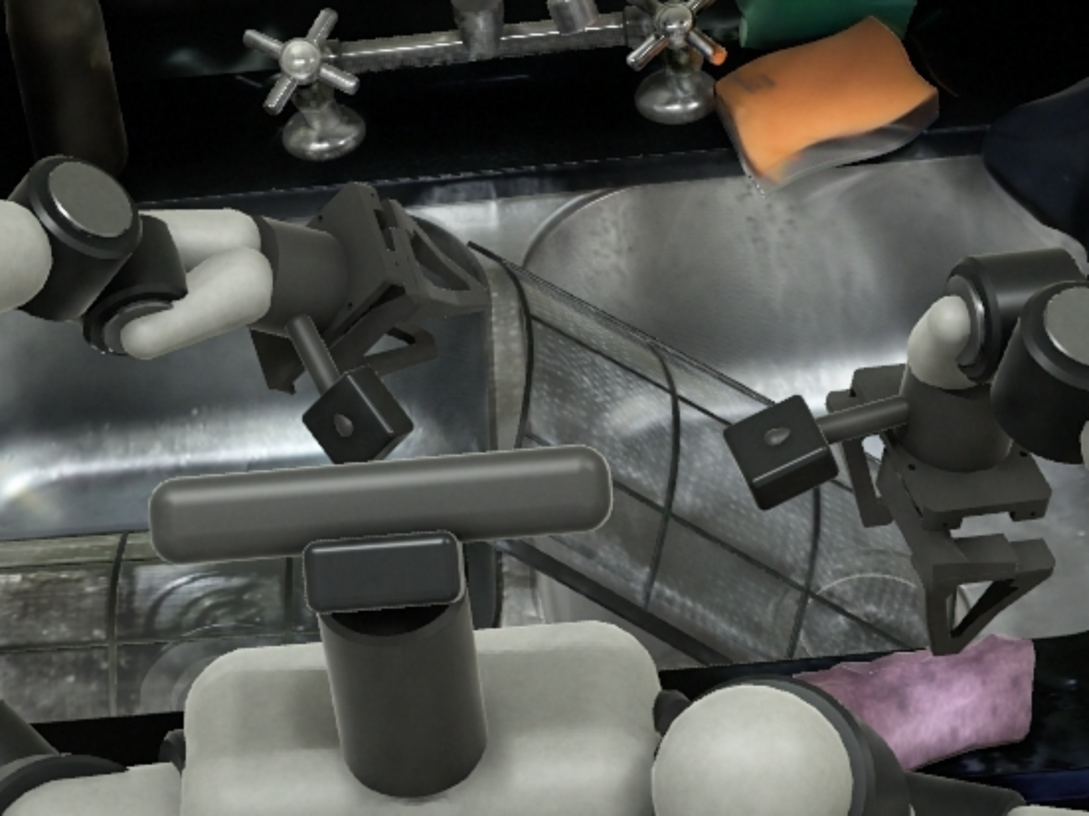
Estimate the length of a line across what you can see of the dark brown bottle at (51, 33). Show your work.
Physical span ~ 5.3 cm
Edge pixels: (10, 42), (103, 23)
Apparent span = sqrt((103 - 10)**2 + (42 - 23)**2) = 95 px
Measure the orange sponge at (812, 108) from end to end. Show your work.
Physical span ~ 11.4 cm
Edge pixels: (731, 140), (914, 70)
Apparent span = sqrt((914 - 731)**2 + (140 - 70)**2) = 196 px
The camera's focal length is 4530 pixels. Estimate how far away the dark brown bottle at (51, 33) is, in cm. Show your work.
Depth = focal length * physical span / apparent span = 4530 * 5.3 / 95 = 252.7 cm
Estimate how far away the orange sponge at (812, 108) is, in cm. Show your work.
Depth = focal length * physical span / apparent span = 4530 * 11.4 / 196 = 263.5 cm
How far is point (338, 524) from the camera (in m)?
1.75
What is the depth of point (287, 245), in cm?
227.1
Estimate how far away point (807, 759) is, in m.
1.78
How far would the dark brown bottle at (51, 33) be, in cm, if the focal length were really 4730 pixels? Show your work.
Depth = focal length * physical span / apparent span = 4730 * 5.3 / 95 = 263.9 cm
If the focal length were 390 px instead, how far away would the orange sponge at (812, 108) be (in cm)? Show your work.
Depth = focal length * physical span / apparent span = 390 * 11.4 / 196 = 22.7 cm
